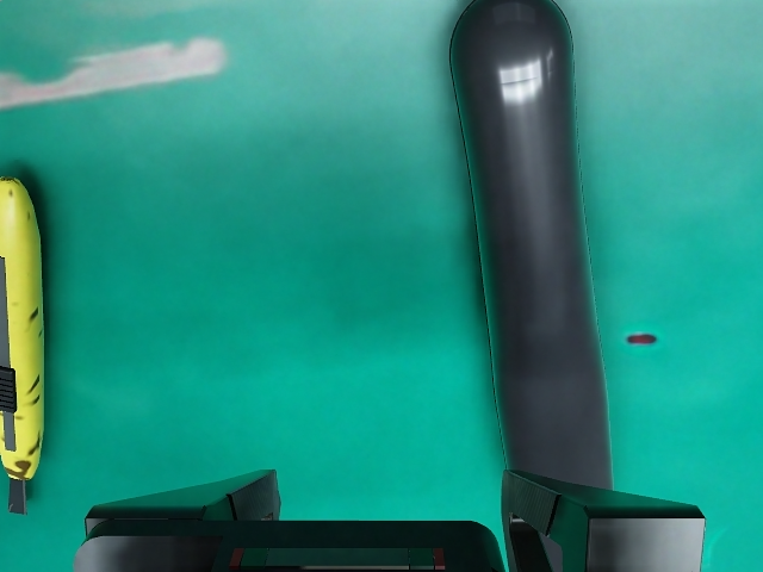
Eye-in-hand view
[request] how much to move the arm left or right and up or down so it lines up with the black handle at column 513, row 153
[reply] You'd go 0.032 metres right and 0.090 metres up.
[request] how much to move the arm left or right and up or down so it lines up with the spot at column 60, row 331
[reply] You'd go 0.112 metres left and 0.026 metres up.
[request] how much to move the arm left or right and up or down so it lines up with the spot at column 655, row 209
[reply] You'd go 0.078 metres right and 0.071 metres up.
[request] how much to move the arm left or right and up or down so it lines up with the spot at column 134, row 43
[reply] You'd go 0.069 metres left and 0.118 metres up.
